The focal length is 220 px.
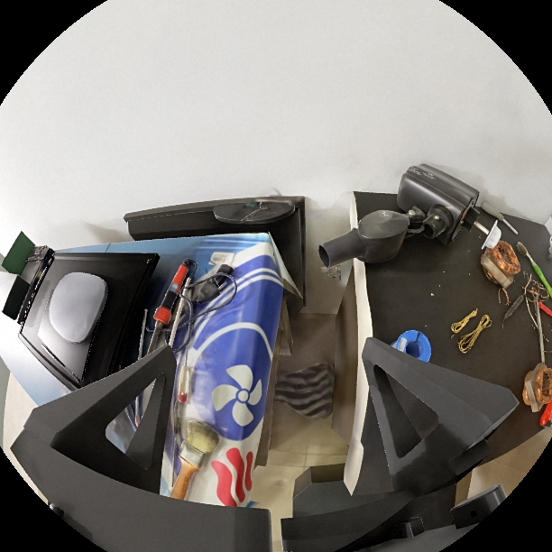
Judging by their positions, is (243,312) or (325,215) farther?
(325,215)

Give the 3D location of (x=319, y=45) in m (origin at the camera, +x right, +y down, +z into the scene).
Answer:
(0.070, -0.360, 0.207)

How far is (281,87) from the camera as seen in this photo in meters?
0.283

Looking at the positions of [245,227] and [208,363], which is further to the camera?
[245,227]

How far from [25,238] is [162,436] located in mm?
1178

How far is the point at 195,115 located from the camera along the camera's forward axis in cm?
33.0

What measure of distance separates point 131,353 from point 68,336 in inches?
6.89

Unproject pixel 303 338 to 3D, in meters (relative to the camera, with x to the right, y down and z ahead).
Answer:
(0.128, 0.292, 1.001)

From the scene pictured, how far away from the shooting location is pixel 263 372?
343 millimetres

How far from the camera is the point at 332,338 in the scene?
98.2 centimetres

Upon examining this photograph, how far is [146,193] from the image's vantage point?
50.7cm

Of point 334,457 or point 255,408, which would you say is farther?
point 334,457

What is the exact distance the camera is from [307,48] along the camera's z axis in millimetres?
215

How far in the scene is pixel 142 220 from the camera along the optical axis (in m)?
0.555

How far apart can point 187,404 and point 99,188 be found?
2.089 ft

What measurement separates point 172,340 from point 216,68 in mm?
471

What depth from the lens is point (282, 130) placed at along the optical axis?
357 millimetres
